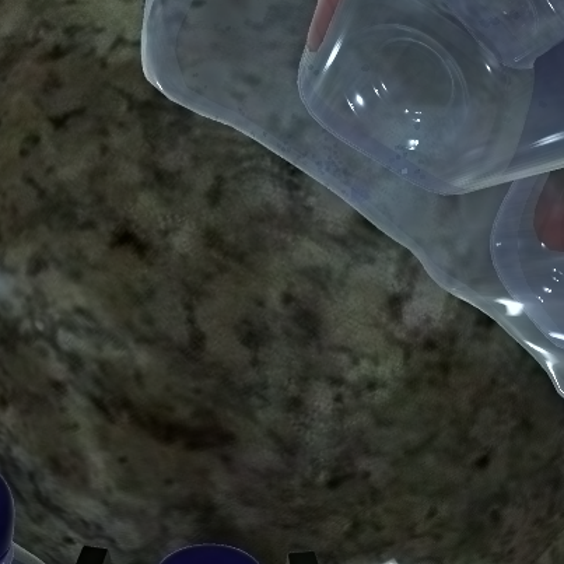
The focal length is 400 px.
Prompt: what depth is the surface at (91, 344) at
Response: 10.0 centimetres

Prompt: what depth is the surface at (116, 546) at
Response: 10.4 centimetres

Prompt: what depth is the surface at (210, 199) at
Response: 10.2 centimetres

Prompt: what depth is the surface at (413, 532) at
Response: 11.6 centimetres

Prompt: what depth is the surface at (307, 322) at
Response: 10.7 centimetres

